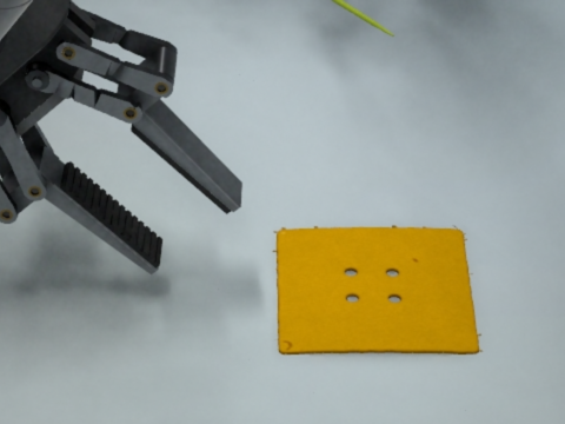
additional distance the point at (x=476, y=153) beyond the point at (x=192, y=383) (centimeters): 15.5
viewer distance to the point at (x=314, y=64) (centimeters): 106.3
the point at (x=32, y=295) distance from lens (centimeters): 88.6
d(the point at (x=476, y=153), the point at (x=32, y=295)) (centimeters): 25.7
estimated 3D distance, the point at (x=314, y=64) to the point at (x=297, y=112) (centimeters): 5.3
